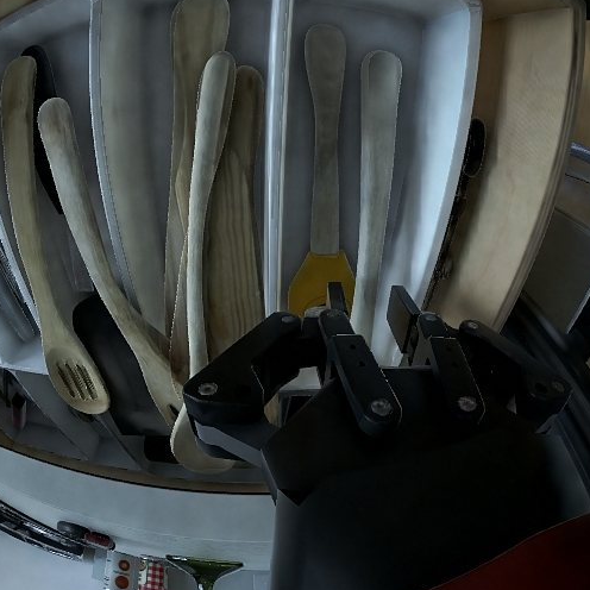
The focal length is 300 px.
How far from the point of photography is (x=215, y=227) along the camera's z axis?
15.3cm

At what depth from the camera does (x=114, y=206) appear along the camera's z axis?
13.7cm

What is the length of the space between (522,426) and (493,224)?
12.4 cm

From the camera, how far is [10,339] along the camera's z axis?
0.210m

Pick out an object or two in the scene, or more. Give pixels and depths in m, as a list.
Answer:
- kitchen utensil (375,93): 0.138 m
- wooden stirring spoon (213,121): 0.123 m
- wooden utensil (54,131): 0.113 m
- wooden slotted spoon (76,374): 0.200 m

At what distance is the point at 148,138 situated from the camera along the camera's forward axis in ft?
0.508

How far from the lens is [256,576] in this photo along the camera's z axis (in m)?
0.511

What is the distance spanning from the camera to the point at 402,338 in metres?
0.139

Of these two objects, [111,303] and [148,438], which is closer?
[111,303]

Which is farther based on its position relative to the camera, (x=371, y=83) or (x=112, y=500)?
(x=112, y=500)

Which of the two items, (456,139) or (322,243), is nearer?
(456,139)

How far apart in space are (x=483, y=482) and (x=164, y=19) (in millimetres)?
229

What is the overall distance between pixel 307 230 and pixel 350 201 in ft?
0.115

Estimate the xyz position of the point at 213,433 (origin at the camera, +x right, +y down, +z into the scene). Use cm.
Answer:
(-2.4, 4.0, 7.9)

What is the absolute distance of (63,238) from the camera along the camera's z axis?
0.612 feet

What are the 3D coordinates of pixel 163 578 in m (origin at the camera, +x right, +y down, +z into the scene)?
(-0.307, 0.652, 0.429)

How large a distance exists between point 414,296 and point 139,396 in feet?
0.739

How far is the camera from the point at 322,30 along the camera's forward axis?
0.121 meters
